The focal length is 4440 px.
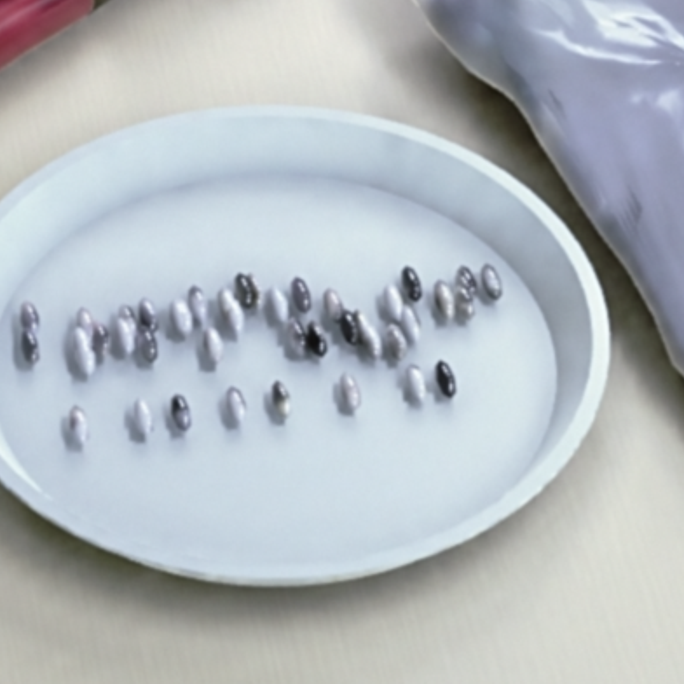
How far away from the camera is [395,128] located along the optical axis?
83.2cm

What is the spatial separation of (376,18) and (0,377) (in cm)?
12.3

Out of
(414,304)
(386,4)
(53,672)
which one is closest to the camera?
(53,672)

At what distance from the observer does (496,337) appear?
80.6 centimetres

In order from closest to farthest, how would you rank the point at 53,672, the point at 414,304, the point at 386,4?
the point at 53,672 < the point at 414,304 < the point at 386,4

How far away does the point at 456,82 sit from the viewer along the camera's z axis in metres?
0.859

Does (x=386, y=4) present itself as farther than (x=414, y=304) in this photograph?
Yes

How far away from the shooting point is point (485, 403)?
794 millimetres

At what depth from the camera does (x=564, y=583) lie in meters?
0.766

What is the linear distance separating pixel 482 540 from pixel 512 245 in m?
0.070

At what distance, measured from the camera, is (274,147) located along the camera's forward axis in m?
0.835

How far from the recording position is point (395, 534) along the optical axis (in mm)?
771

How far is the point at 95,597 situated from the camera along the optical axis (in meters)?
0.762

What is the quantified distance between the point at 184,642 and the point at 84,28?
0.161 meters

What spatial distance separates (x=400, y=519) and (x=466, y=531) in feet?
0.061

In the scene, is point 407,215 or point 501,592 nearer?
point 501,592

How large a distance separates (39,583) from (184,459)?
37mm

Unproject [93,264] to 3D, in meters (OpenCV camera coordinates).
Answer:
(-0.046, -0.014, 0.817)

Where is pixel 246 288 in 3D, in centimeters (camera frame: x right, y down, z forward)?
(-1.7, -1.0, 80.8)

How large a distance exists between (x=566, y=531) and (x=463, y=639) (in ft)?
0.103

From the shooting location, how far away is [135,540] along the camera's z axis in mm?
769

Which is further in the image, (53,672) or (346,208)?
(346,208)

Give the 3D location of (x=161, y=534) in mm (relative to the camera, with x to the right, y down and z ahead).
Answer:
(-31, 33, 770)
